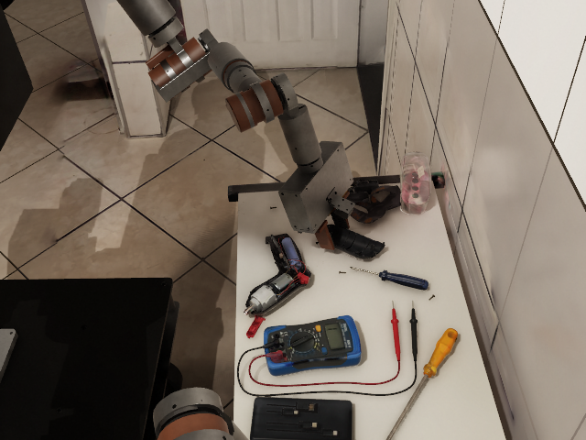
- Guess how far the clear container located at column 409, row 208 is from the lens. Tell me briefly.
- Close to 119.3 centimeters.
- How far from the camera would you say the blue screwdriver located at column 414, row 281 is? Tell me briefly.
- Maybe 107.9 centimeters.
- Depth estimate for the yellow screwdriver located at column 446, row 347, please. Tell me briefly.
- 98.0 centimeters.
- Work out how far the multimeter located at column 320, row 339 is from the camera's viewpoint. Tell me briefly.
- About 99.1 centimeters from the camera.
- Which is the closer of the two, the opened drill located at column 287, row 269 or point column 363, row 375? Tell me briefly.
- Point column 363, row 375 is closer to the camera.
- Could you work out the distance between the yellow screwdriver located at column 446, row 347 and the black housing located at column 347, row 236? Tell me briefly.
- Straight line: 27.7 centimeters.
